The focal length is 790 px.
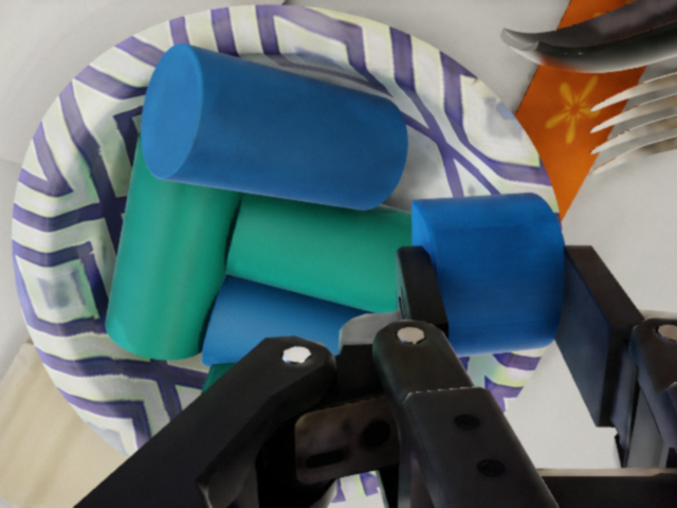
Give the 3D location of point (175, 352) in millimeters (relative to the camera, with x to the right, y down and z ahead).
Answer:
(-46, 28, 222)

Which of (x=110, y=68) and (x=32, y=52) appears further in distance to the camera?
(x=32, y=52)

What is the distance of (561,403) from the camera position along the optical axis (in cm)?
27.1

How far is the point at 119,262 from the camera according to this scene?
21.7 centimetres

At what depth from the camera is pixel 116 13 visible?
219 millimetres

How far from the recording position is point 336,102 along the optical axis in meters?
0.190

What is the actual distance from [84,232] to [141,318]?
0.031m

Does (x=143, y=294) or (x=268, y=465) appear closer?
(x=268, y=465)

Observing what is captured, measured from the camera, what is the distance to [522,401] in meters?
0.271

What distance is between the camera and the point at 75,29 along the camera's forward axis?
22.1 centimetres

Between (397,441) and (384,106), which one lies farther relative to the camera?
(384,106)

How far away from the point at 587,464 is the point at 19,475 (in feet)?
0.660

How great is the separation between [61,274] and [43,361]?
28 mm

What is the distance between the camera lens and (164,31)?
18.9cm

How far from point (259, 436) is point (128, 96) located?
4.56 inches

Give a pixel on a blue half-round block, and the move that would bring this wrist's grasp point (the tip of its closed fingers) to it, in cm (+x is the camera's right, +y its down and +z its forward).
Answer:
[483, 246], offset (-0.3, -0.8, -1.0)

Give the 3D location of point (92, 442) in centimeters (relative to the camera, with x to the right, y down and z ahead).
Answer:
(-8.5, 6.5, 27.3)

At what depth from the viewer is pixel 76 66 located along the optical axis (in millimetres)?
225
